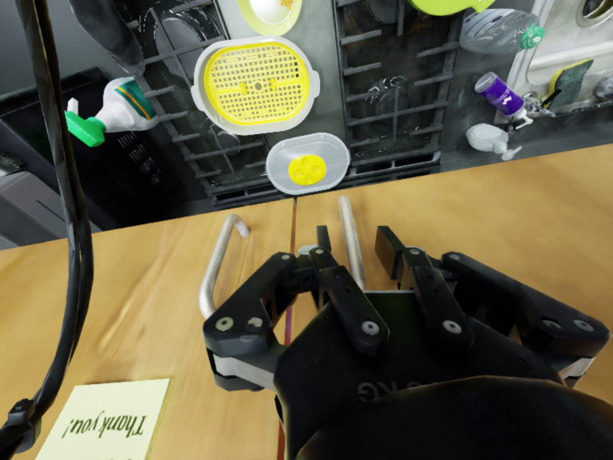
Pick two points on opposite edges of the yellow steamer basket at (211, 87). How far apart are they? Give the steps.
Real size ≈ 23.7 cm
Opposite edges: (205, 90), (308, 76)
Size in the image = sqrt((308 - 205)^2 + (90 - 76)^2) = 104 px
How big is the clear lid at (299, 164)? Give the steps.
Real size ≈ 24.9 cm
Opposite edges: (265, 171), (350, 156)
Size in the image = sqrt((350 - 265)^2 + (171 - 156)^2) = 86 px
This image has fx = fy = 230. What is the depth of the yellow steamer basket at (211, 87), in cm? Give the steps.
Depth = focal length * real size / size in the image = 230 * 23.7 / 104 = 52.4 cm
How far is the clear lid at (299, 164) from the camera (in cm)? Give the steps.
Depth = focal length * real size / size in the image = 230 * 24.9 / 86 = 66.6 cm
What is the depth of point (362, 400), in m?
0.056
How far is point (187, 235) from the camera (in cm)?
26.2
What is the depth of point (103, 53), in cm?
57.2
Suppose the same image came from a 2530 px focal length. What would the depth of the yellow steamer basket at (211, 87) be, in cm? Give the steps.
Depth = focal length * real size / size in the image = 2530 * 23.7 / 104 = 576.5 cm
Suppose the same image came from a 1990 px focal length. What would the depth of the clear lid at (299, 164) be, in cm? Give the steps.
Depth = focal length * real size / size in the image = 1990 * 24.9 / 86 = 576.2 cm
